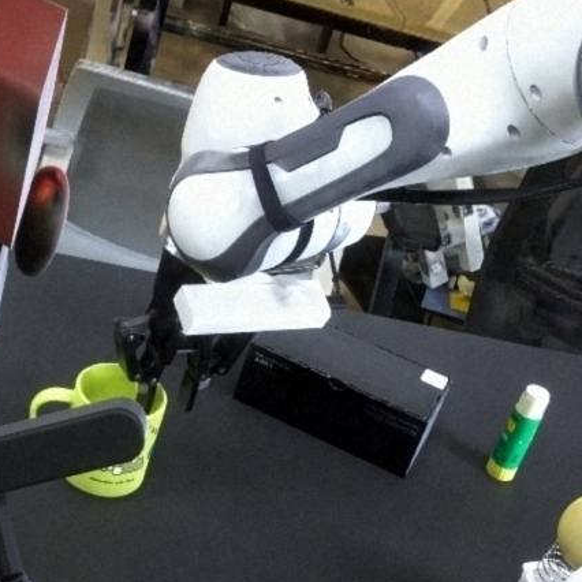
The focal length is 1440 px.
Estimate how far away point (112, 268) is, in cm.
168.3
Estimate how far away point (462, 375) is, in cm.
168.2
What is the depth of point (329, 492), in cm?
144.0
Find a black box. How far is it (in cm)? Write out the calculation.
Location: (402, 436)
Endpoints: (250, 345), (430, 429)
Apparent span = √((430 - 250)² + (429 - 345)²) = 199 px
Real span ≈ 20.3 cm
Distance from the camera = focal length × real span / apparent span = 1440 × 20.3 / 199 = 146.9 cm
